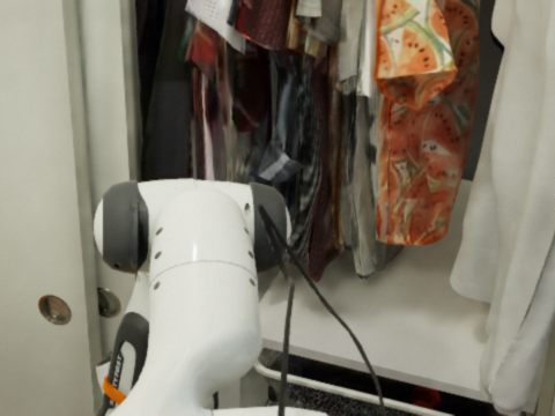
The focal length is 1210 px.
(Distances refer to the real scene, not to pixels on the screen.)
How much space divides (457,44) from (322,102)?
218 mm

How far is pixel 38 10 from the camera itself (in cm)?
157.9

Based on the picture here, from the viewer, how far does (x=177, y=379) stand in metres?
1.125

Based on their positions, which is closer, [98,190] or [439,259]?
[98,190]

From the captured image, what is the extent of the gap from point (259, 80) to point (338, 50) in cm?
14.6

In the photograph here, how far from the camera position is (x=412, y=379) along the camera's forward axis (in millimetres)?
1799

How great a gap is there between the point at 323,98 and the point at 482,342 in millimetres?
459

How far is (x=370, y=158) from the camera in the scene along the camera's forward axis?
183.1cm

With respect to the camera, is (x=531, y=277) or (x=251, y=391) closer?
(x=531, y=277)

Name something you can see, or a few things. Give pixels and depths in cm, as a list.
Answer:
- orange patterned shirt [415,96]: 164.7 cm

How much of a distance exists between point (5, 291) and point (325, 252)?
497 mm

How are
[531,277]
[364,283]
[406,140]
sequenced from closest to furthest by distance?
1. [531,277]
2. [406,140]
3. [364,283]

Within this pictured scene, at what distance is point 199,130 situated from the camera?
171.3cm

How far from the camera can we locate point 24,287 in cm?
184.6

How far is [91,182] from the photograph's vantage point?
1.751 m

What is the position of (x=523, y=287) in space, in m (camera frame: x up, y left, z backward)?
(-0.098, -0.305, -1.493)

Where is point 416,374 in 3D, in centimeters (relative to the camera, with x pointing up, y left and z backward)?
(-24.8, -20.7, -179.2)

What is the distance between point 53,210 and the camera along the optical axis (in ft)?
5.732
